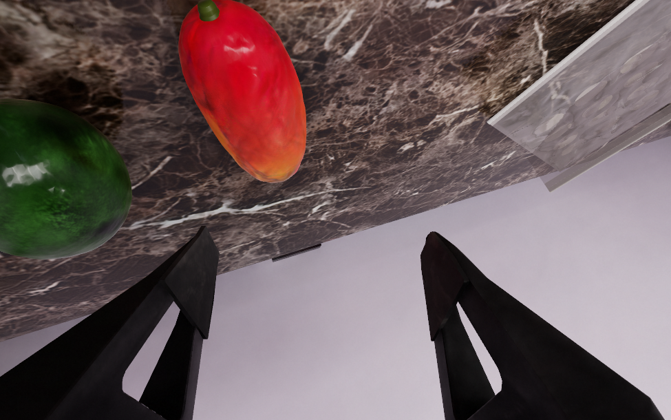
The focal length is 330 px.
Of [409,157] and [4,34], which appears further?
[409,157]

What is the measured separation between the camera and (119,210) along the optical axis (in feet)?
0.524

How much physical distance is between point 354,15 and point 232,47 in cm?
8.0

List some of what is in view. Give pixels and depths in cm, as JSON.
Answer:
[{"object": "translucent zip top bag", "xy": [631, 84], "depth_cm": 27.9}, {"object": "red orange mango", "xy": [245, 51], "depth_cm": 12.3}]

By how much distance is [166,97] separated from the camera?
6.82 inches

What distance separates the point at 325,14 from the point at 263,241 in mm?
251

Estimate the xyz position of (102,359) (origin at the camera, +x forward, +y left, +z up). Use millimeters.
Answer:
(70, 50, -32)

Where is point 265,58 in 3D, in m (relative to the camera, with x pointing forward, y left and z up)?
(0.129, 0.027, 0.059)

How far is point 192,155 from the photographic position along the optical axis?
0.215 meters

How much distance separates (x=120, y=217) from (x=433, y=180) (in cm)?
31.5

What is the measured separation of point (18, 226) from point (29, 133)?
3.7 centimetres

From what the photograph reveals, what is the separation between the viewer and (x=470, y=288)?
9.3 centimetres

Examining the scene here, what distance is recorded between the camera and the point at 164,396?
0.105 m

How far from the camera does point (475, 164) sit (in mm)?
388

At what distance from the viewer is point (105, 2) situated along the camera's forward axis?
12.9cm

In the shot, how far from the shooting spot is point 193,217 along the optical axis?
27.8cm

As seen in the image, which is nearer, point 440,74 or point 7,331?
point 440,74

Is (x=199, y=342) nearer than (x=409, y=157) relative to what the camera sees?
Yes
